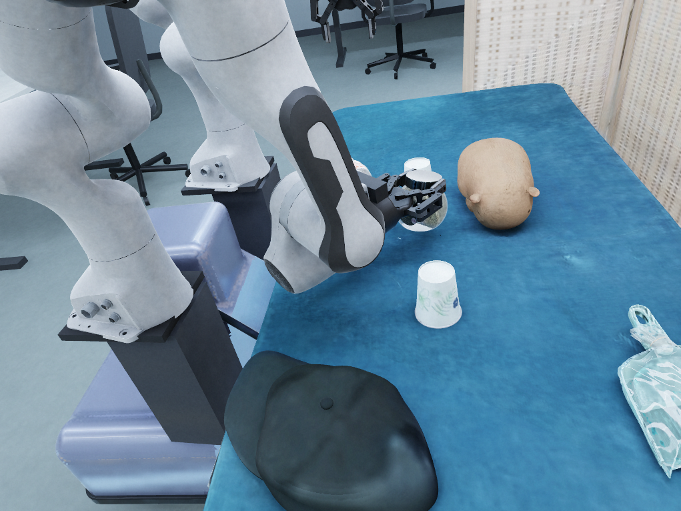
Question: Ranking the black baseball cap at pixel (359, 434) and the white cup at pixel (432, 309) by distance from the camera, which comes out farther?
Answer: the white cup

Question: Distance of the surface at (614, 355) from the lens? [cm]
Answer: ~62.1 cm

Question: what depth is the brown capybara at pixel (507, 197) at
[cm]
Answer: ~81.8 cm

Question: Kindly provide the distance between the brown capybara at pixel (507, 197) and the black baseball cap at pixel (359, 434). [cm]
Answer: ~51.5 cm

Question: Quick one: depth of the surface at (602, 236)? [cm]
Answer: ~82.0 cm

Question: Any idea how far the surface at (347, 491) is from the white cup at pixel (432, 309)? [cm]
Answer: ~30.5 cm

